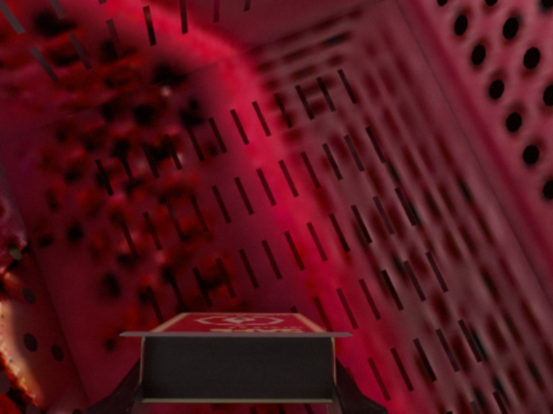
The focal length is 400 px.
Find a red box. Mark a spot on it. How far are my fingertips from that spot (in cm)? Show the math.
Where the fingertips would meet: at (239, 344), depth ≈ 14.5 cm
Red box: at (233, 348), depth ≈ 12.3 cm
Forward = object depth - fingertip depth = 12.3 - 14.5 = -2.2 cm
Right of the fingertips ≈ -0.1 cm
Down from the fingertips ≈ -0.7 cm
Distance = √(forward² + right² + down²) = √((-2.2)² + (-0.1)² + (-0.7)²) = 2.3 cm
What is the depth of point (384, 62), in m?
0.263
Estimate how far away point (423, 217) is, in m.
0.246
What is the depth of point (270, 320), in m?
0.164
